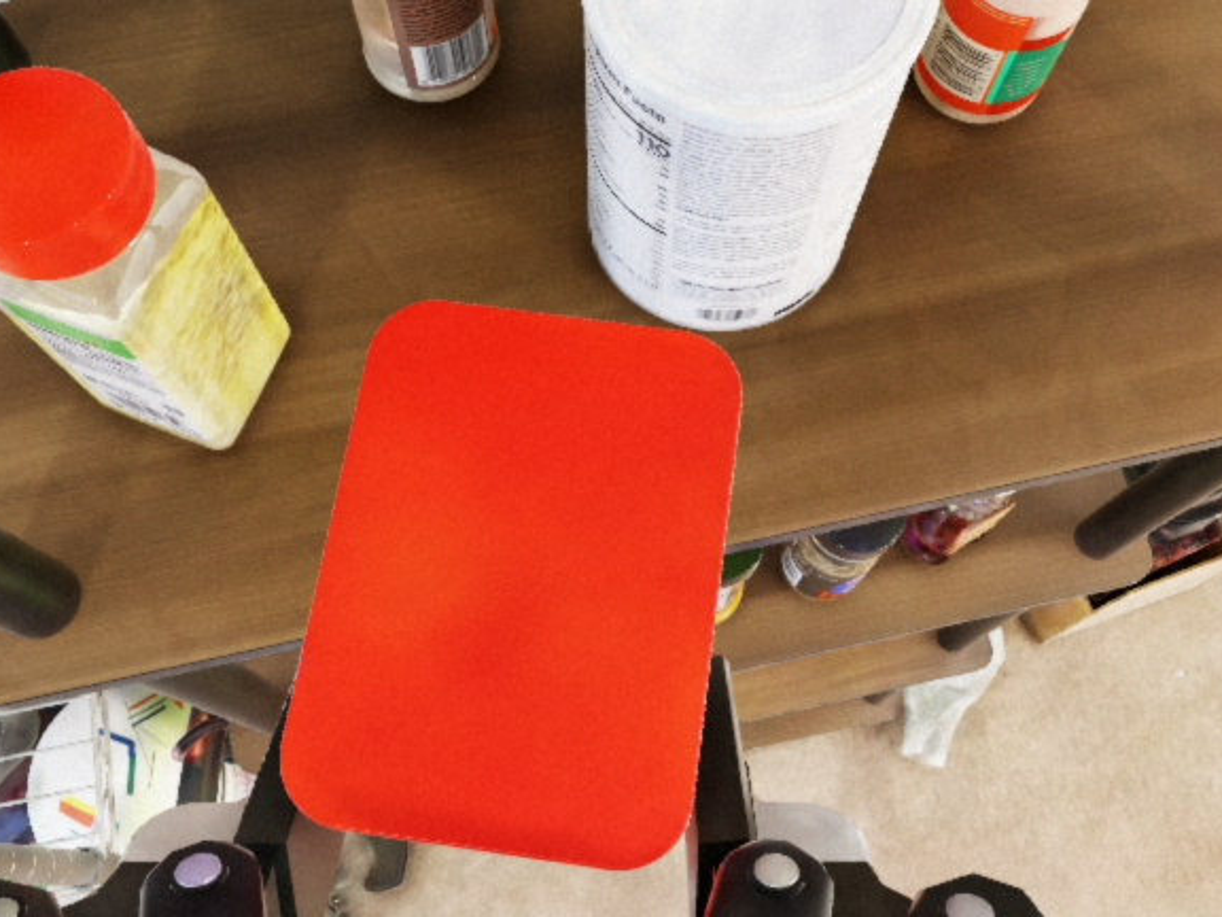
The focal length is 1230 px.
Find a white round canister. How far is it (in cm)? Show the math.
Location: (705, 264)
Edges: (588, 167), (856, 206)
Size in the image = √((856 − 588)² + (206 − 167)²) = 271 px
Real size ≈ 9.2 cm
Depth = focal length × real size ÷ size in the image = 1230 × 9.2 ÷ 271 = 41.8 cm
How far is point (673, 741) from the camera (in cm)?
13.7
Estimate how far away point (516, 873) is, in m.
1.418
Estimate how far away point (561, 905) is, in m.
1.406
